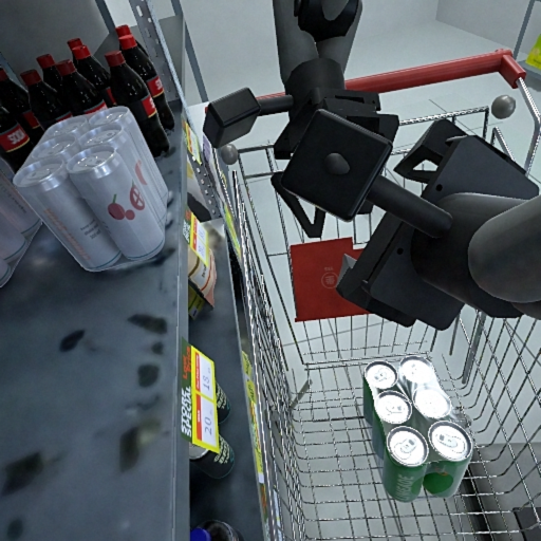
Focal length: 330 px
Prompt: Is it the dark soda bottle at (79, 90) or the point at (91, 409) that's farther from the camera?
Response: the dark soda bottle at (79, 90)

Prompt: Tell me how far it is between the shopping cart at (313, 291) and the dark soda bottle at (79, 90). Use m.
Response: 0.527 m

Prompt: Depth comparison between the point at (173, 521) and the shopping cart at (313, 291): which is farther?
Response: the shopping cart at (313, 291)

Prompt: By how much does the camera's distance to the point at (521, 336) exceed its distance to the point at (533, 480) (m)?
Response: 0.426 m

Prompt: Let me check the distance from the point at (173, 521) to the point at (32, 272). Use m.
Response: 0.388 m

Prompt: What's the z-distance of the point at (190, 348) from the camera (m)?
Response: 0.369 m

